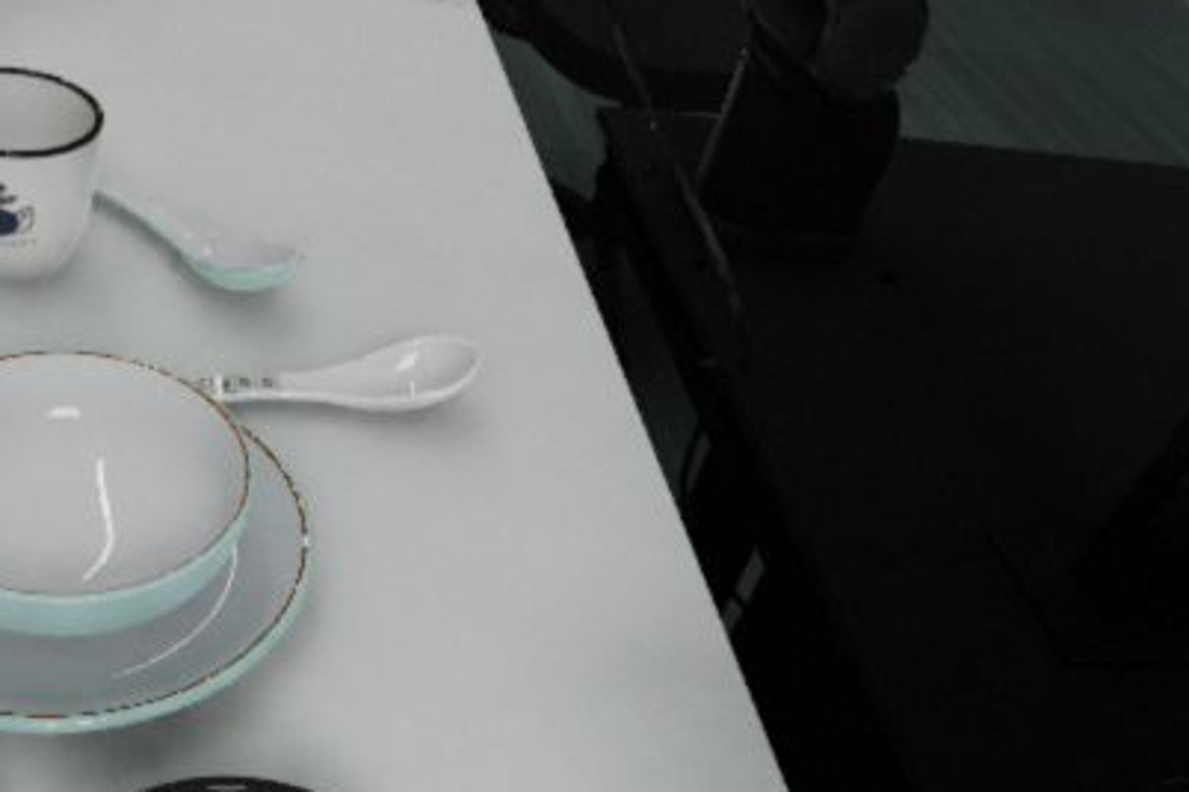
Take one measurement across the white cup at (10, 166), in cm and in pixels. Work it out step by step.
Actual size ≈ 9.3 cm
Opposite edges: (10, 68), (10, 277)
Size in pixels = 277 - 68 = 209 px
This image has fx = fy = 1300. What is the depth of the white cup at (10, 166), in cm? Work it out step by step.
Depth = focal length × actual size / size in pixels = 1300 × 9.3 / 209 = 57.8 cm
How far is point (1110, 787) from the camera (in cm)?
50.9
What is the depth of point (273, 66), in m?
0.795
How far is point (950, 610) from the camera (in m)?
0.566
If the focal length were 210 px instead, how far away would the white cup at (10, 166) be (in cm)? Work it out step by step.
Depth = focal length × actual size / size in pixels = 210 × 9.3 / 209 = 9.3 cm
